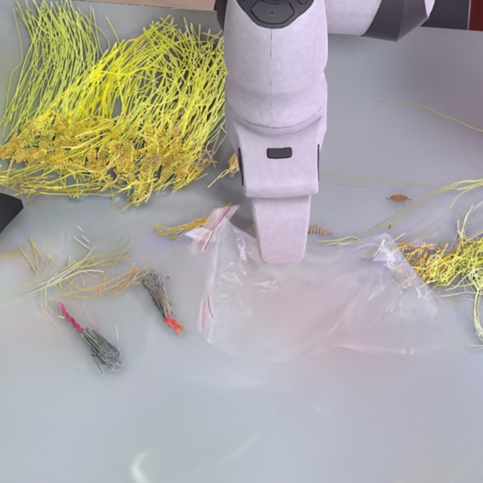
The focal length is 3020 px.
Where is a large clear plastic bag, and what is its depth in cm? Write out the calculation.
Location: (320, 296)
Endpoints: (205, 277), (447, 309)
Size in pixels = sqrt((447 - 205)**2 + (309 - 277)**2) = 244 px
Physical size ~ 21.3 cm
Depth = focal length * physical size / size in pixels = 3020 * 21.3 / 244 = 263.6 cm
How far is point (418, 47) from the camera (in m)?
2.861
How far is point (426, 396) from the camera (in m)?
2.596
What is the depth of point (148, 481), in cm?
255.1
